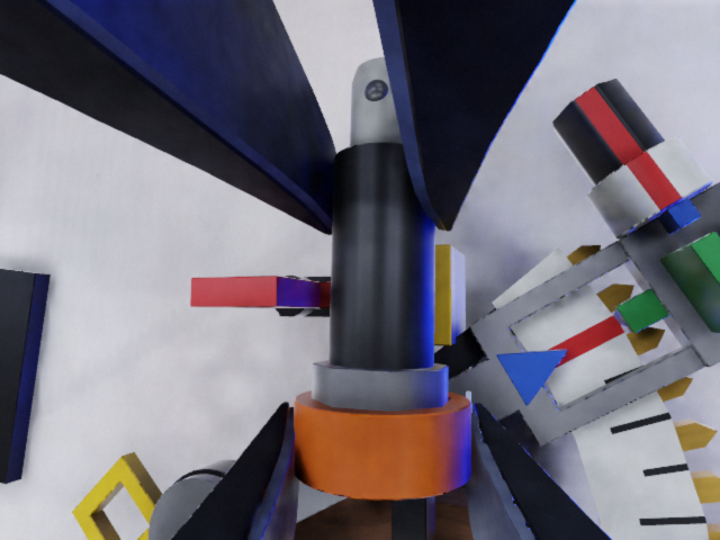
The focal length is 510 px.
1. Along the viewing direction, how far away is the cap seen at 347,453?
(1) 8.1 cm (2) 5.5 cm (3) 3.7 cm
(1)
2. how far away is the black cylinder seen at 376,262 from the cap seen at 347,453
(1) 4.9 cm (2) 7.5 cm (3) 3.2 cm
(3)
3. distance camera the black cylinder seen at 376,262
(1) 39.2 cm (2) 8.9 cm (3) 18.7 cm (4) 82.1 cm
(2)
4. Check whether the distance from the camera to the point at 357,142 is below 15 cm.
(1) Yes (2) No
(1)
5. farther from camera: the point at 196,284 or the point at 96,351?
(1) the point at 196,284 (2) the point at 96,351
(2)
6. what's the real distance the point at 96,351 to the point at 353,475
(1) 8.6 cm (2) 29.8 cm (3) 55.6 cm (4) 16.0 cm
(4)
